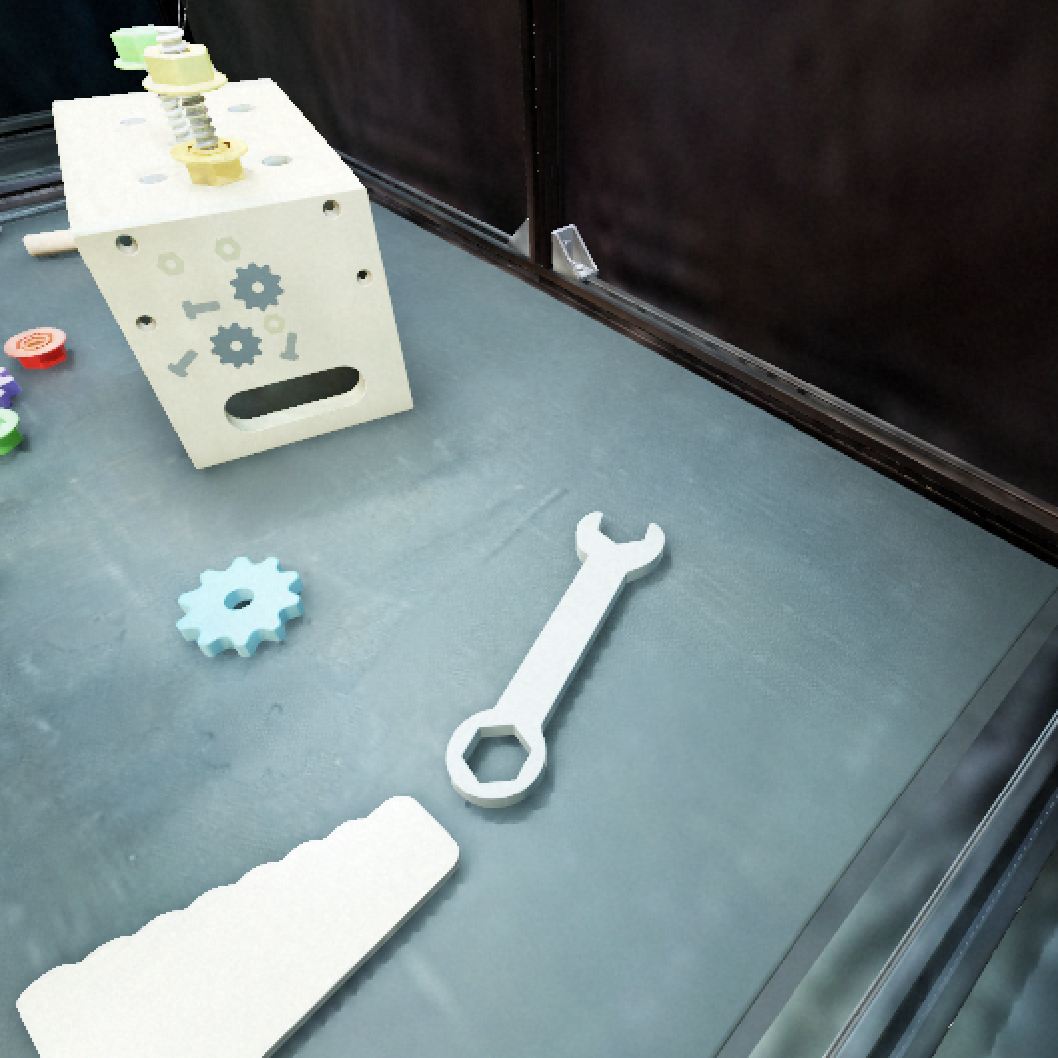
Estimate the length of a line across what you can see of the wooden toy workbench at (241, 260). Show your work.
Real size ≈ 12.6 cm
Endpoints: (100, 291), (375, 231)
Apparent size = sqrt((375 - 100)^2 + (291 - 231)^2) = 281 px
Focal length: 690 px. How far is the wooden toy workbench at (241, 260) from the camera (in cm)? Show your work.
Distance from the camera = focal length * real size / apparent size = 690 * 12.6 / 281 = 30.9 cm
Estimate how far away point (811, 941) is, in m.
0.24
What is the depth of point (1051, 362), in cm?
32.9
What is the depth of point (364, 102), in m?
0.61
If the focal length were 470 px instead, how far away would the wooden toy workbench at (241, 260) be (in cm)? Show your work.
Distance from the camera = focal length * real size / apparent size = 470 * 12.6 / 281 = 21.1 cm
